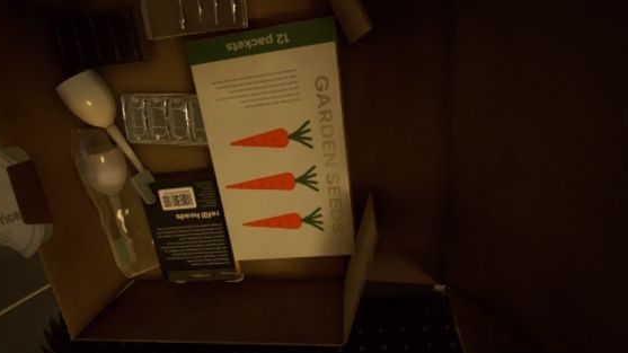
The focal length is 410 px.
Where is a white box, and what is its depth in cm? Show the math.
Location: (277, 206)
Edge pixels: (260, 29), (282, 258)
Size in the image = √((282 − 260)² + (258 − 29)²) = 230 px
Actual size ≈ 18.6 cm
Depth = focal length × actual size ÷ size in the image = 410 × 18.6 ÷ 230 = 33.2 cm
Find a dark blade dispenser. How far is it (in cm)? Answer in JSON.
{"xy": [78, 47], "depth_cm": 34.7}
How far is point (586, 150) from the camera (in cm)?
21.8
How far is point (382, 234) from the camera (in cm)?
37.3
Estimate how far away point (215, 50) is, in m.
0.31
